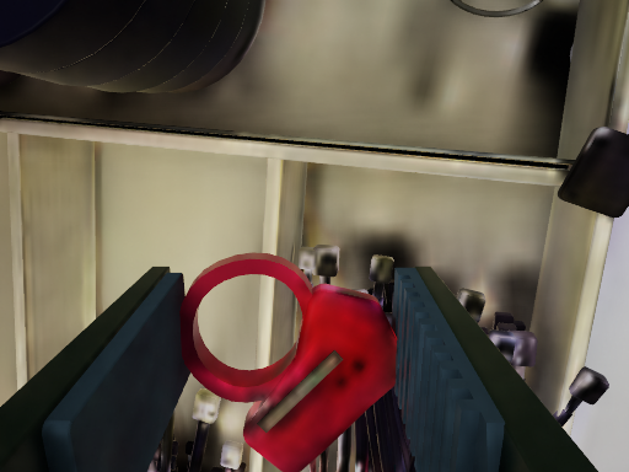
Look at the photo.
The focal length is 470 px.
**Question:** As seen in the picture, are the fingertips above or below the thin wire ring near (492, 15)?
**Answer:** In the picture, the fingertips are below the thin wire ring near (492, 15).

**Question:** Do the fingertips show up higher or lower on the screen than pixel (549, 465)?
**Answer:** The fingertips are higher in the picture.

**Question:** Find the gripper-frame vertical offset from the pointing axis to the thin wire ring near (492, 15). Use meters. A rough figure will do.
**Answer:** The gripper's vertical error to the thin wire ring near (492, 15), expressed in its own frame, is 0.07 m up.

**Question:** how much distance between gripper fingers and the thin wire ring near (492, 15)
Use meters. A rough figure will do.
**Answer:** The fingertips are 0.14 m from the thin wire ring near (492, 15).

